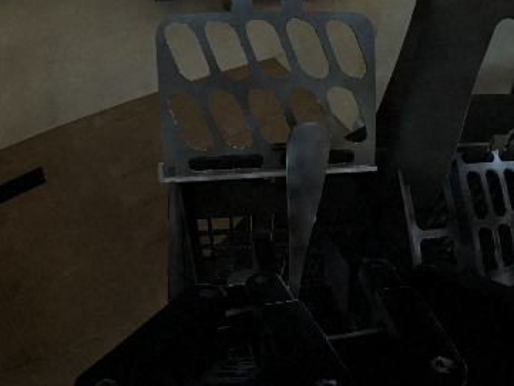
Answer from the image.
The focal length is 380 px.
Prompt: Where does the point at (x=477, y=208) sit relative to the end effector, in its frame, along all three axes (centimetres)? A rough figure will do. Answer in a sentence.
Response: The move is 12 cm to the right, 1 cm up and 3 cm forward.

